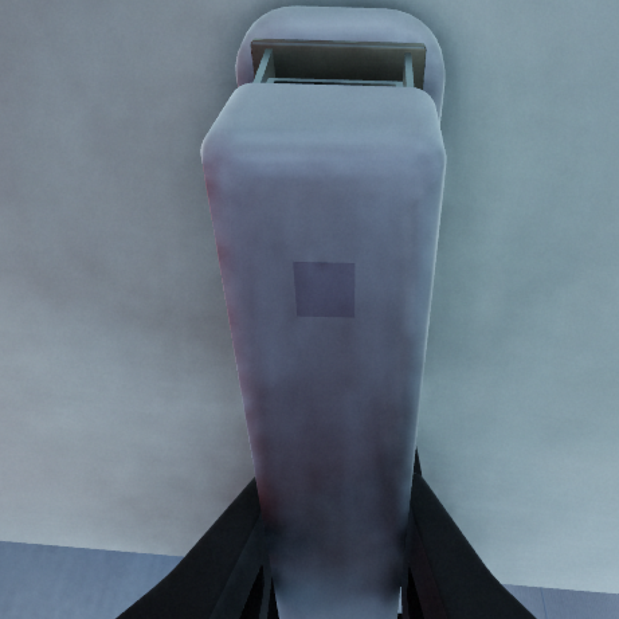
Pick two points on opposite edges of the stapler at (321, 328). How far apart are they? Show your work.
Actual size ≈ 2.1 cm
Edge pixels: (229, 326), (428, 331)
Size in the image = √((428 − 229)² + (331 − 326)²) = 199 px
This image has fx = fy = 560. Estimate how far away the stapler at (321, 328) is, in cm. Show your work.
Distance from the camera = focal length × actual size / size in the image = 560 × 2.1 / 199 = 5.9 cm
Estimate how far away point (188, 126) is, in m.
0.08
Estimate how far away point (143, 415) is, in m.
0.14
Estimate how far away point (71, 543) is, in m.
0.20
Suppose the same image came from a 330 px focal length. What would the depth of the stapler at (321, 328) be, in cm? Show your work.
Distance from the camera = focal length × actual size / size in the image = 330 × 2.1 / 199 = 3.5 cm
